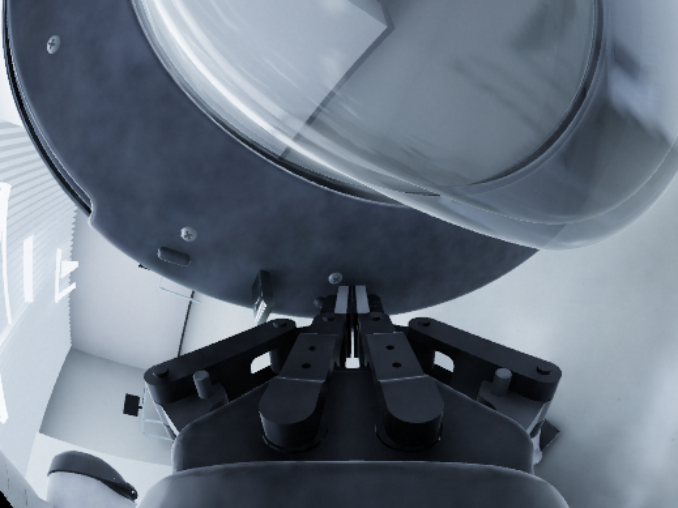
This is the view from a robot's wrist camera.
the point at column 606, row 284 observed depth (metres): 0.327
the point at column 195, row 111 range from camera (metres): 0.092
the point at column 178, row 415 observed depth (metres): 0.066
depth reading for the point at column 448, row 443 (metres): 0.051
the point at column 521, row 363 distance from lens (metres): 0.073
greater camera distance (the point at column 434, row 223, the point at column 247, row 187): point at column 434, row 223
